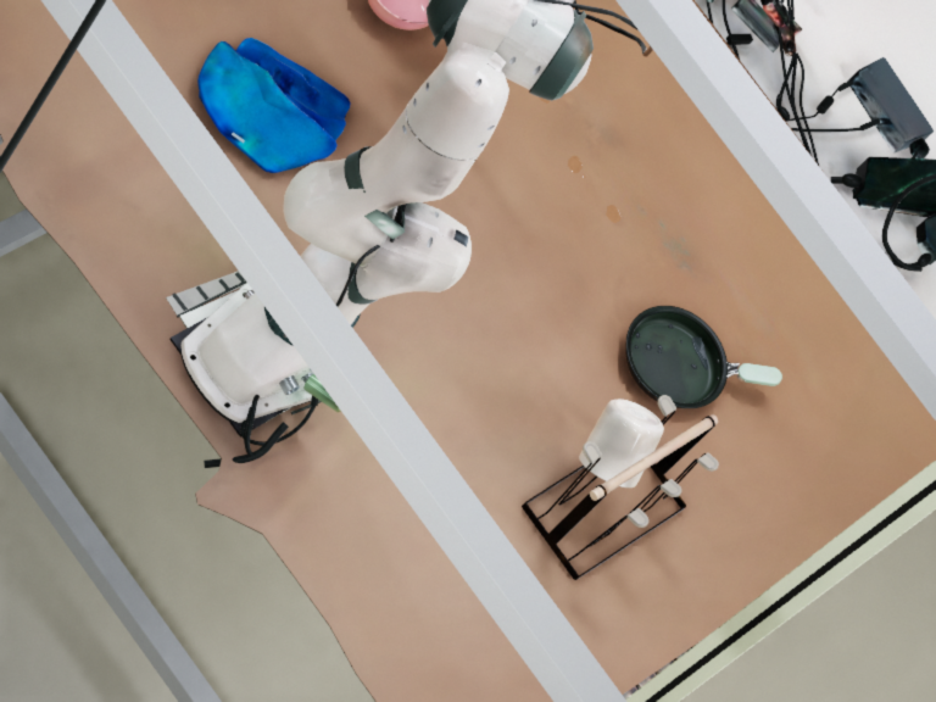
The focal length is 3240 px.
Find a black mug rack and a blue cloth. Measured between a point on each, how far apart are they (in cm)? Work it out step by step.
Black mug rack: at (670, 457), depth ≈ 458.1 cm
Blue cloth: at (304, 111), depth ≈ 461.0 cm
Offset in the image plane ≈ 71.6 cm
Depth offset = 461.0 − 458.1 = 2.9 cm
Straight-line distance = √(offset in the image plane² + depth offset²) = √(71.6² + 2.9²) = 71.7 cm
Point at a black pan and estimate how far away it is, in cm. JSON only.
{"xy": [687, 372], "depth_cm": 472.6}
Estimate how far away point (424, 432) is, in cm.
299.4
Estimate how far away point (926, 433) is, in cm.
486.8
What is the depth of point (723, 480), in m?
4.671
